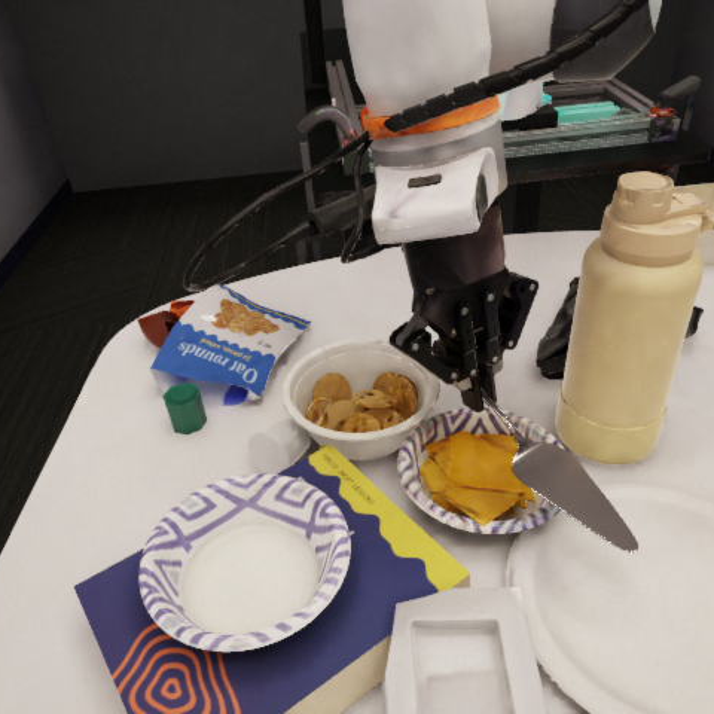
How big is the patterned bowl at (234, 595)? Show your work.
Physical span ~ 14.9 cm
Edge pixels: (147, 610), (341, 513)
Apparent span = sqrt((341 - 147)**2 + (610 - 513)**2) = 217 px
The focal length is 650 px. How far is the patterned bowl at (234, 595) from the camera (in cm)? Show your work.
Depth = focal length * physical span / apparent span = 650 * 14.9 / 217 = 44.6 cm
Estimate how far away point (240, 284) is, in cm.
94.4
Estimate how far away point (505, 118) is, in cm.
97.5
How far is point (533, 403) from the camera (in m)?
0.69
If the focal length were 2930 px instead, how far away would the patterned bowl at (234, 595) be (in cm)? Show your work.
Depth = focal length * physical span / apparent span = 2930 * 14.9 / 217 = 201.2 cm
